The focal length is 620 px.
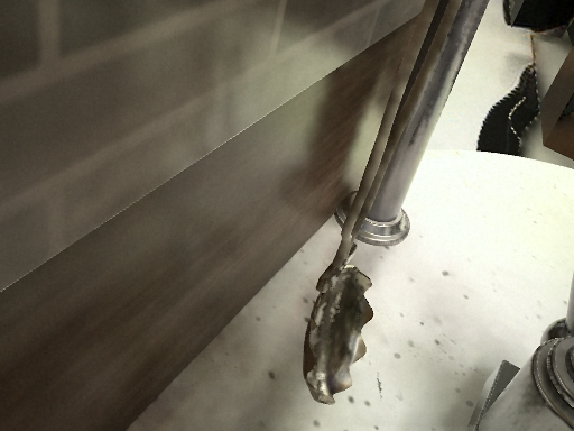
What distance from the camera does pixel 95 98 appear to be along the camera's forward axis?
0.273 feet

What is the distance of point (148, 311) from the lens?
0.642 ft

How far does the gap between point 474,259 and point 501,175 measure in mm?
100

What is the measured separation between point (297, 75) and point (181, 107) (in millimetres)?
44

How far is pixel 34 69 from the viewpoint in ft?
0.234

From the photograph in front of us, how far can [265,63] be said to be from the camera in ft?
0.402

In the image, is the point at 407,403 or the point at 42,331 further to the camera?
the point at 407,403

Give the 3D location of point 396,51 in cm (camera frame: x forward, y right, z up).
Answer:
(29.9, 5.2, 7.9)

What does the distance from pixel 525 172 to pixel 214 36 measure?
375 mm

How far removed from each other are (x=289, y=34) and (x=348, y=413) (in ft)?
0.576

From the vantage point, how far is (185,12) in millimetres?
91

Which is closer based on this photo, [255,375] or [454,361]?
[255,375]

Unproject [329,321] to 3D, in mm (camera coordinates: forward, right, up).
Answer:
(185, 12, -31)

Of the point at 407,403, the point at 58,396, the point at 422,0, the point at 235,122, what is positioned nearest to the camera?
the point at 235,122

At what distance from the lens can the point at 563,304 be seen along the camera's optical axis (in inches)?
13.17

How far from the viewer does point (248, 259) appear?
258mm

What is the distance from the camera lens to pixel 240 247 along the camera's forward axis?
0.242m

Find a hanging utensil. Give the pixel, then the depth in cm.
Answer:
(339,351), 19.3 cm
